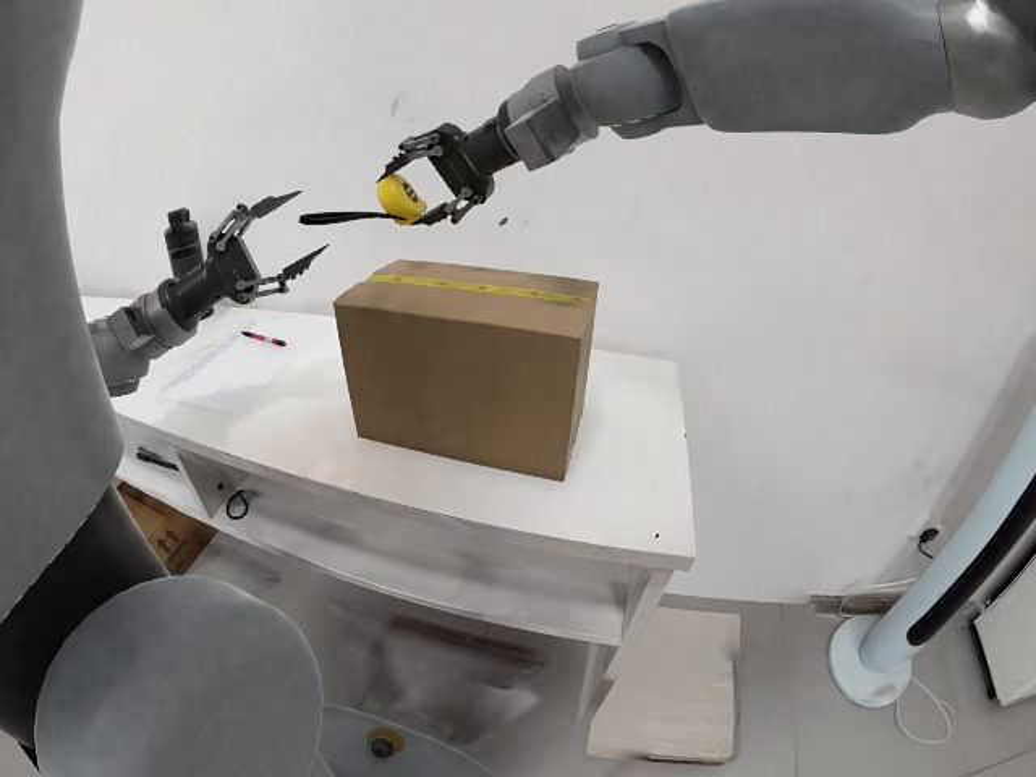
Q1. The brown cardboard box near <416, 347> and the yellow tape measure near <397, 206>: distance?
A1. 15.9 centimetres.

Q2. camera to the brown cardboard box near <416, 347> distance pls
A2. 45.4 centimetres.

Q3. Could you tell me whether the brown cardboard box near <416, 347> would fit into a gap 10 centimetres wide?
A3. No.

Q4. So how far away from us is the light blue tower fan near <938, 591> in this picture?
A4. 64.2 centimetres.

